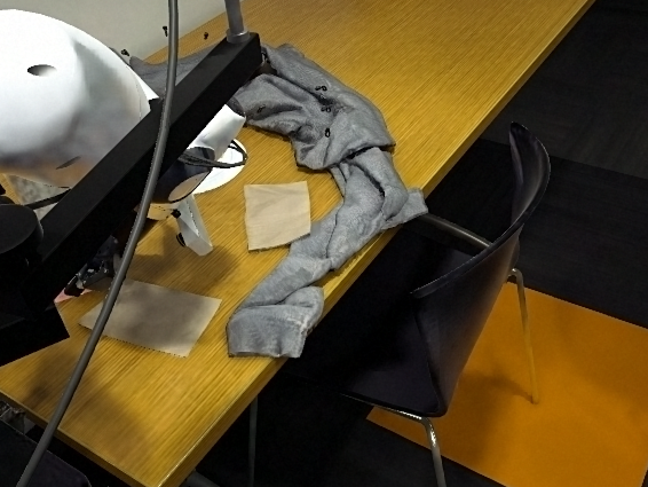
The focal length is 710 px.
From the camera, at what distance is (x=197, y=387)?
84.3 cm

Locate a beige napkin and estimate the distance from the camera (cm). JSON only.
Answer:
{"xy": [273, 209], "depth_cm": 109.6}

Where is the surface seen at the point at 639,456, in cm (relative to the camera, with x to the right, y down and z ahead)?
(70.8, 47.8, 157.9)

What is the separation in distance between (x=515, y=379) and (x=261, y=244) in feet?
3.28

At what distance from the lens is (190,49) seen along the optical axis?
1.56m

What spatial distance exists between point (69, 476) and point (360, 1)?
1344 millimetres

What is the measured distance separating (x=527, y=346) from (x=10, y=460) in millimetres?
1180

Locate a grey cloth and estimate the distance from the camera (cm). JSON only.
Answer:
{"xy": [365, 155], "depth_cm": 109.7}

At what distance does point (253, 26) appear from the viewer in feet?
5.34

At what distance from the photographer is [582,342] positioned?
1844 millimetres

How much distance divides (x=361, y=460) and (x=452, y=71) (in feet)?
2.93

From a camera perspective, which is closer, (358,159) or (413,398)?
(358,159)

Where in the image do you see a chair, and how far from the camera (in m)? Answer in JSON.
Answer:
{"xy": [386, 323], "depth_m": 1.382}

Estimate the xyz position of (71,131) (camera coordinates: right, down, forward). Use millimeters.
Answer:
(-151, -67, 424)

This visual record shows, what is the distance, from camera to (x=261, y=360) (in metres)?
0.87

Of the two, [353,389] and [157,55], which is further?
[157,55]

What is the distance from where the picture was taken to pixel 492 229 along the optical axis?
7.289 feet

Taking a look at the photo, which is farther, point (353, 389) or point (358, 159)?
point (353, 389)

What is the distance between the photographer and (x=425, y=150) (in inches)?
46.73

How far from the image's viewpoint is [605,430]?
1.64 metres
